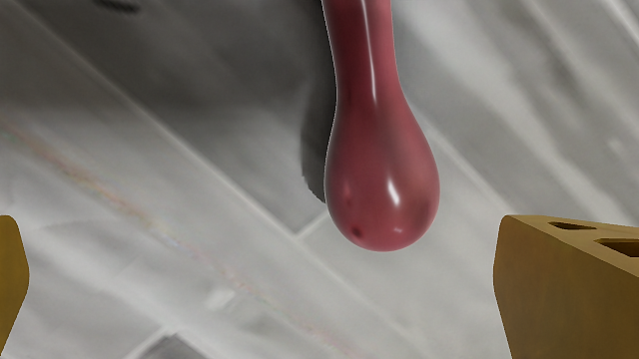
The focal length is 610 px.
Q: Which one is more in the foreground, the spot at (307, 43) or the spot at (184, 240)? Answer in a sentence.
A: The spot at (307, 43) is closer.
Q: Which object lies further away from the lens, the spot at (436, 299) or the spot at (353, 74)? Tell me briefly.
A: Farther: the spot at (436, 299)
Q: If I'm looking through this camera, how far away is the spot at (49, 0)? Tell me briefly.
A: 189 millimeters, roughly.
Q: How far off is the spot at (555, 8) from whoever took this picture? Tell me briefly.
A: Somewhere near 186 millimeters.
